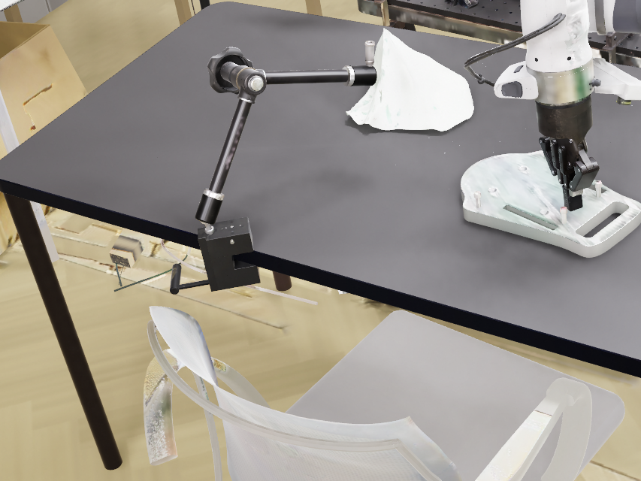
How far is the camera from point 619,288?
1.755 m

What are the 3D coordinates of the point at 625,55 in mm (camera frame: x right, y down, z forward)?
(527, -319, 2244)

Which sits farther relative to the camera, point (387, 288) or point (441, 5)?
point (441, 5)

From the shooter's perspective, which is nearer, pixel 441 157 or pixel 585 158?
pixel 585 158

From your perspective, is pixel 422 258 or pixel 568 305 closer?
pixel 568 305

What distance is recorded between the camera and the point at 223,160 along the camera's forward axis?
1906 millimetres

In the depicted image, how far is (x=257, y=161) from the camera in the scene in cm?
215.1

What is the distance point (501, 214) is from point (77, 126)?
847 millimetres

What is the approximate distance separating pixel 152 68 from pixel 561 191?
0.912m

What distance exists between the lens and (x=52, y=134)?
2.327m

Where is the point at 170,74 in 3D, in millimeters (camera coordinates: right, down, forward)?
(-283, -312, 2446)

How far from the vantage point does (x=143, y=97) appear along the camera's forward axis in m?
2.390

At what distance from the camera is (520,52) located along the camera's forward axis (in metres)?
2.317

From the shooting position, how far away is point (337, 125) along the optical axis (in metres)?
2.207

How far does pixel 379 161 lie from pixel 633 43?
0.520m

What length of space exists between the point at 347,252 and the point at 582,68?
44.1 centimetres

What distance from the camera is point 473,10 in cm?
243.4
